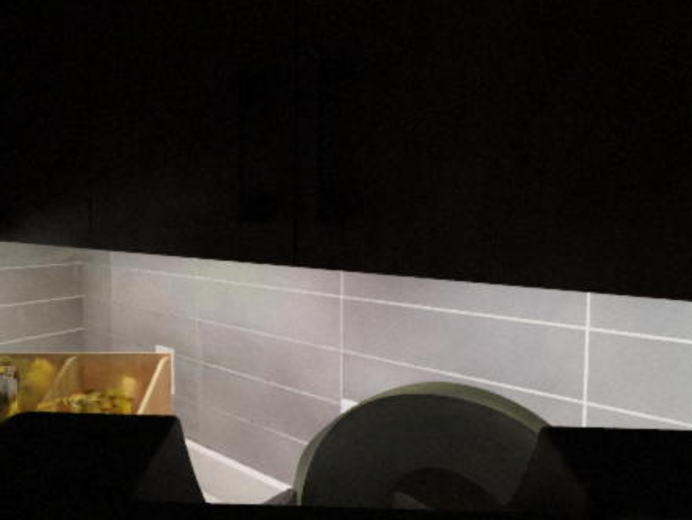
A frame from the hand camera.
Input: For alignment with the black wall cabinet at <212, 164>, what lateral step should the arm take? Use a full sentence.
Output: With respect to the gripper tips, the lateral displacement of the black wall cabinet at <212, 164> is 6.2 inches to the left.
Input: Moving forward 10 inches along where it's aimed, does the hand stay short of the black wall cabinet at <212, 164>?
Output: yes
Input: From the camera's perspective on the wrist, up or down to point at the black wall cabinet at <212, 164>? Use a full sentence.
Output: To line up on the black wall cabinet at <212, 164>, the camera view shows the gripper should go up.
